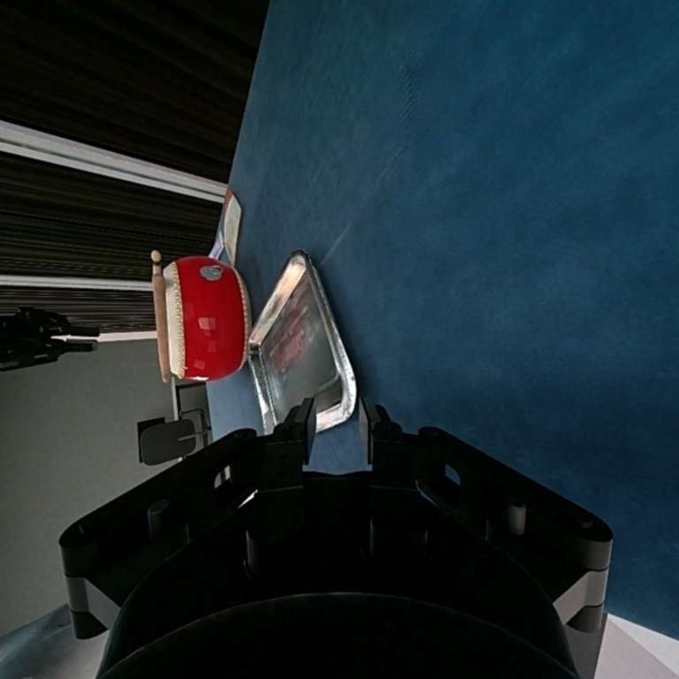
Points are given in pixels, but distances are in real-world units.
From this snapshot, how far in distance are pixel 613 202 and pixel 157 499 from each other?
0.592ft

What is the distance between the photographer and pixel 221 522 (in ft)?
0.205

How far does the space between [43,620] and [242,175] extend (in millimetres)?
876

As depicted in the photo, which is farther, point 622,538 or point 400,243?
point 400,243

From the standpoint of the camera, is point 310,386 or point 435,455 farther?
point 310,386

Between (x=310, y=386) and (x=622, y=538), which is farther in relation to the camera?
(x=310, y=386)

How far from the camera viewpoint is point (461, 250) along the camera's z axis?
5.36 inches

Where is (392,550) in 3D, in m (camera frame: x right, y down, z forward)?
(0.010, 0.041, 0.048)

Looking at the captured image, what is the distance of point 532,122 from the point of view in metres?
0.107

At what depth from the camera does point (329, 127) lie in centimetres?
22.4

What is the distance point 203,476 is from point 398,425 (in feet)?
0.255

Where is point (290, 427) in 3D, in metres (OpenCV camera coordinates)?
(-0.022, 0.039, 0.108)

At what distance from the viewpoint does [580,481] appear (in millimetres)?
103

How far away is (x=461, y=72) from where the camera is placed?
0.130 metres

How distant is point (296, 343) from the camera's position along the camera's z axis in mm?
302

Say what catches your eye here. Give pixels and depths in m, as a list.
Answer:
- red drum (215, 318): 0.384 m
- drumstick (160, 315): 0.397 m
- silver metal tray (306, 359): 0.285 m

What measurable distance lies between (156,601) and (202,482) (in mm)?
37

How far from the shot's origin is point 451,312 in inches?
5.64
